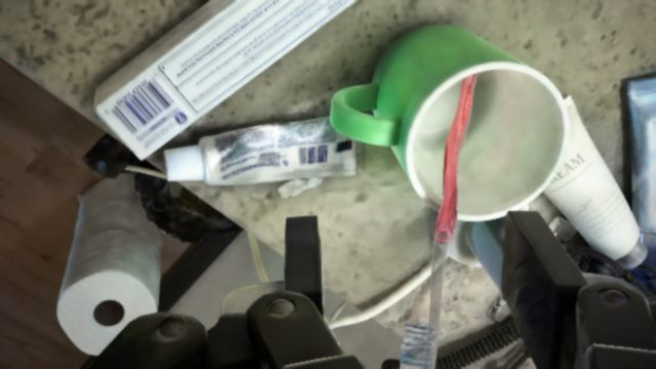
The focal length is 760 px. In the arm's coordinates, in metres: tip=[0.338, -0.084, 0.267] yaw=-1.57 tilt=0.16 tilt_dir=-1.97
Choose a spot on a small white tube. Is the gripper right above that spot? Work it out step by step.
Small white tube: at (311, 141)
Where the gripper would land: (290, 34)
Offset right in the image ≈ 0.012 m
Offset up in the image ≈ -0.063 m
Image right, in the arm's axes = (cos(yaw), sin(yaw)) = (cos(-1.57), sin(-1.57)) = (0.001, -1.000)
Image up, in the arm's axes = (-sin(yaw), cos(yaw)) = (1.000, 0.001)
Move = offset right * image right + offset up * image up = 0.012 * (0.001, -1.000) + (-0.063) * (1.000, 0.001) = (-0.063, -0.012) m
Target = tip + move = (0.338, -0.084) + (-0.063, -0.012) = (0.275, -0.096) m
Length of the move = sqrt((-0.063)^2 + (-0.012)^2) = 0.064 m
Lined up (within 0.02 m)? 0.064 >= 0.02, so no
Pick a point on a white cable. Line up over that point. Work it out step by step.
White cable: at (427, 271)
Where the gripper would land: (290, 34)
Offset right in the image ≈ 0.081 m
Offset up in the image ≈ -0.154 m
Image right, in the arm's axes = (cos(yaw), sin(yaw)) = (cos(-1.57), sin(-1.57)) = (0.001, -1.000)
Image up, in the arm's axes = (-sin(yaw), cos(yaw)) = (1.000, 0.001)
Move = offset right * image right + offset up * image up = 0.081 * (0.001, -1.000) + (-0.154) * (1.000, 0.001) = (-0.154, -0.081) m
Target = tip + move = (0.338, -0.084) + (-0.154, -0.081) = (0.184, -0.165) m
Length of the move = sqrt((-0.154)^2 + (-0.081)^2) = 0.174 m
Lined up to begin with (within 0.02 m)? 0.174 >= 0.02, so no
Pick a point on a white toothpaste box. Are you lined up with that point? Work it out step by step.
White toothpaste box: at (186, 84)
Where the gripper would land: (290, 34)
Offset right in the image ≈ -0.050 m
Offset up in the image ≈ -0.020 m
Image right, in the arm's axes = (cos(yaw), sin(yaw)) = (cos(-1.57), sin(-1.57)) = (0.001, -1.000)
Image up, in the arm's axes = (-sin(yaw), cos(yaw)) = (1.000, 0.001)
Move = offset right * image right + offset up * image up = -0.050 * (0.001, -1.000) + (-0.020) * (1.000, 0.001) = (-0.020, 0.050) m
Target = tip + move = (0.338, -0.084) + (-0.020, 0.050) = (0.318, -0.034) m
Length of the move = sqrt((-0.020)^2 + 0.050^2) = 0.054 m
Lined up (within 0.02 m)? 0.054 >= 0.02, so no
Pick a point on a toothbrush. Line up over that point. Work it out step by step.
Toothbrush: at (426, 345)
Where the gripper would land: (290, 34)
Offset right in the image ≈ 0.032 m
Offset up in the image ≈ -0.089 m
Image right, in the arm's axes = (cos(yaw), sin(yaw)) = (cos(-1.57), sin(-1.57)) = (0.001, -1.000)
Image up, in the arm's axes = (-sin(yaw), cos(yaw)) = (1.000, 0.001)
Move = offset right * image right + offset up * image up = 0.032 * (0.001, -1.000) + (-0.089) * (1.000, 0.001) = (-0.089, -0.032) m
Target = tip + move = (0.338, -0.084) + (-0.089, -0.032) = (0.249, -0.116) m
Length of the move = sqrt((-0.089)^2 + (-0.032)^2) = 0.095 m
Lined up to begin with (within 0.02 m)? 0.095 >= 0.02, so no
